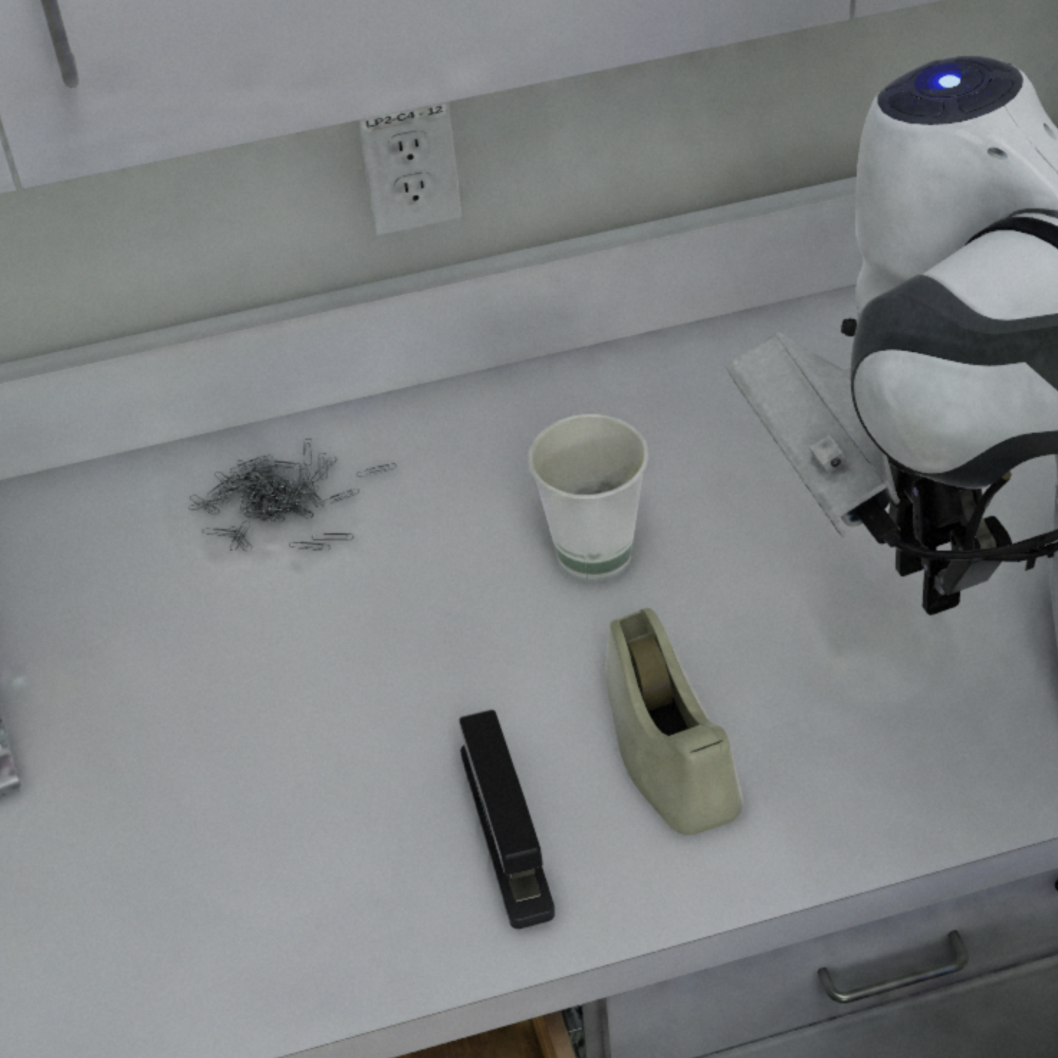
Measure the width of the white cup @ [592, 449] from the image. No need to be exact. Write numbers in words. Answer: Eight centimetres.
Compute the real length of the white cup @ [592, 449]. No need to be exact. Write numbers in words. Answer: Twelve centimetres.
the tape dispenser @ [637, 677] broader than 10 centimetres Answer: Nope.
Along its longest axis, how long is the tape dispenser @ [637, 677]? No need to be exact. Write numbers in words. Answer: Sixteen centimetres.
